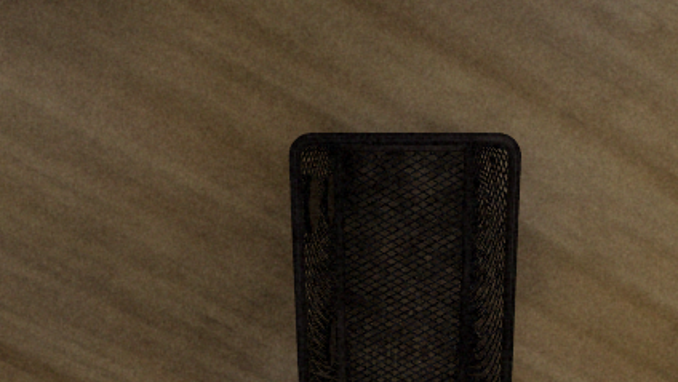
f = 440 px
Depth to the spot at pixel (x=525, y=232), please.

17.3 centimetres

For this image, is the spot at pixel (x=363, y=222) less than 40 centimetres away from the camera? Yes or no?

Yes

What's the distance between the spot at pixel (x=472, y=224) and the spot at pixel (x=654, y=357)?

10.1 centimetres

